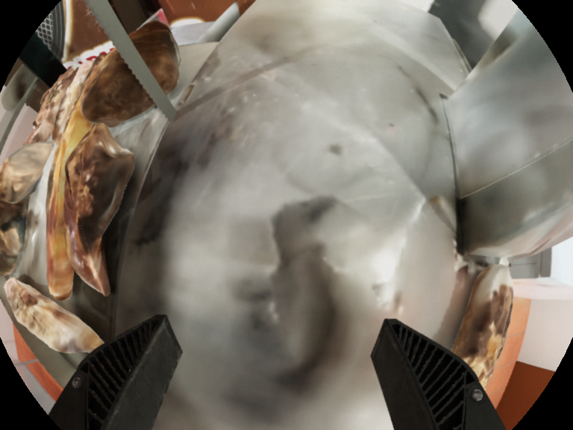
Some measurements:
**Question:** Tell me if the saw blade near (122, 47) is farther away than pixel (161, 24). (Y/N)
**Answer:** N

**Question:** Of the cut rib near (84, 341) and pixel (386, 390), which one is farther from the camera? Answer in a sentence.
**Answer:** Comparing how far pixel (386, 390) and the cut rib near (84, 341) are from the camera, the farther is the cut rib near (84, 341).

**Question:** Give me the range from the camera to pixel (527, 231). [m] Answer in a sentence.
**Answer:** The camera's distance to pixel (527, 231) comes out to 0.082 m.

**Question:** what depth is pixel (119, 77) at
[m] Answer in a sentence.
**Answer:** The distance from the camera to pixel (119, 77) is 0.135 m.

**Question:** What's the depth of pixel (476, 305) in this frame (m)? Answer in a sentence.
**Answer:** From where the picture was taken, pixel (476, 305) is about 0.126 m away.

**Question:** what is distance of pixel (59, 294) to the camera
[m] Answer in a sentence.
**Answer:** Pixel (59, 294) lies at roughly 0.122 m from the camera.

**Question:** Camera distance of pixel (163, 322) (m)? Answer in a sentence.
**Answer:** The estimated depth of pixel (163, 322) from the camera is 0.069 m.

